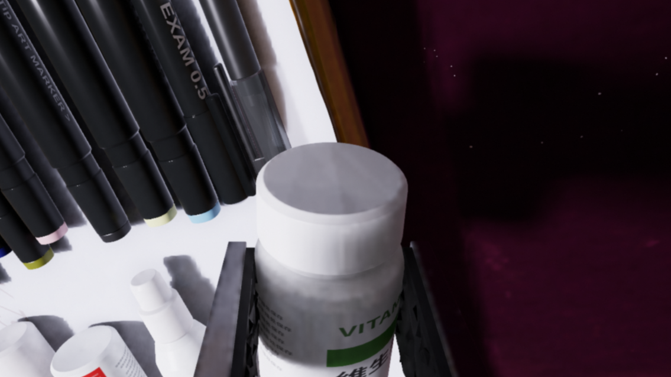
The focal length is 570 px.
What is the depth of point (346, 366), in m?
0.13
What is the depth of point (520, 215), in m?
0.20
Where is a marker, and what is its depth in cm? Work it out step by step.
Pixel: (77, 56)
Endpoints: (54, 68), (96, 44)
Apparent size = sqrt((96 - 54)^2 + (68 - 44)^2) = 48 px
True size ≈ 1.6 cm
Depth = focal length * true size / apparent size = 570 * 1.6 / 48 = 19.0 cm
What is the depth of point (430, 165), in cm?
19.5
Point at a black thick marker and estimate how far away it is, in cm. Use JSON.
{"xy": [45, 116], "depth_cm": 19.6}
